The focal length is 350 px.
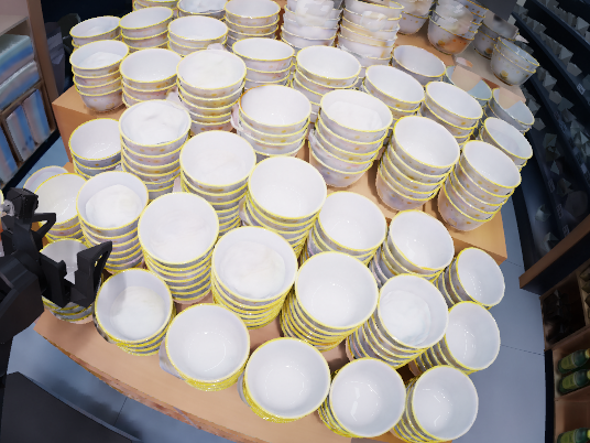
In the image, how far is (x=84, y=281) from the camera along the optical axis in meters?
0.34

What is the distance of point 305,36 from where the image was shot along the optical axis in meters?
0.63

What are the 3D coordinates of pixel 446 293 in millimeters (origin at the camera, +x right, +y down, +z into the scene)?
(273, 131, 592)

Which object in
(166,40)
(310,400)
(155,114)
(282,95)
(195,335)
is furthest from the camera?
(166,40)

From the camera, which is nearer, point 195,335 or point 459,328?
point 195,335

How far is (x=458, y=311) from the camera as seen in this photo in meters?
0.55

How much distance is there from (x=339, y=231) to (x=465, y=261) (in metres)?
0.26

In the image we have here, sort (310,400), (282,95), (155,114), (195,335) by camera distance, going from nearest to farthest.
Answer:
(310,400)
(195,335)
(155,114)
(282,95)

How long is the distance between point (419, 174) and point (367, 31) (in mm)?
291

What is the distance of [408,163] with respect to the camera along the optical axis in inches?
20.70

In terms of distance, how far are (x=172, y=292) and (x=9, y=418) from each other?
3.231 feet

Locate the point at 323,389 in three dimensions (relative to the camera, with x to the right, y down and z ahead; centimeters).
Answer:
(4.1, 23.8, 46.4)

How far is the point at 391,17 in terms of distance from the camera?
56.7 cm

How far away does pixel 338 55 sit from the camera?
0.63m

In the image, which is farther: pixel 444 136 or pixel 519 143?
pixel 519 143

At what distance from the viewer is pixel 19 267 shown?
0.28 meters

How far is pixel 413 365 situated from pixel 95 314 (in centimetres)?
53.9

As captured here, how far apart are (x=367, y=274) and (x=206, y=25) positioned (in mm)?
581

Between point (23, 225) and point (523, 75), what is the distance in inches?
37.16

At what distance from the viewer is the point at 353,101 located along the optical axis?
589 millimetres

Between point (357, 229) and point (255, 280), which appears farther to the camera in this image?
point (357, 229)

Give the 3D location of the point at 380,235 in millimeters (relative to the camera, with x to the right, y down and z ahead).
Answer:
(140, 23, 572)

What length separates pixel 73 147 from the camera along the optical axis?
55.4 centimetres
